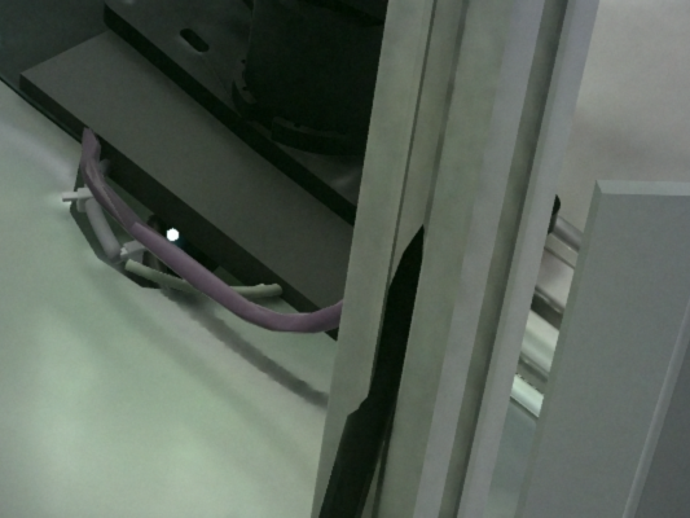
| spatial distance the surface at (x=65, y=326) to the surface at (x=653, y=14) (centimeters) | 32.0 |
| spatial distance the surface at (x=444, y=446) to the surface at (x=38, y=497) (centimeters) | 30.0 |
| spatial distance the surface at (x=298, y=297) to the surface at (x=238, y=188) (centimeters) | 5.8 |
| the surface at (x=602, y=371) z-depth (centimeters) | 50.7 |
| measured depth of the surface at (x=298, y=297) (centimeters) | 87.8 |
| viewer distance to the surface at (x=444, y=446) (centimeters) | 53.6 |
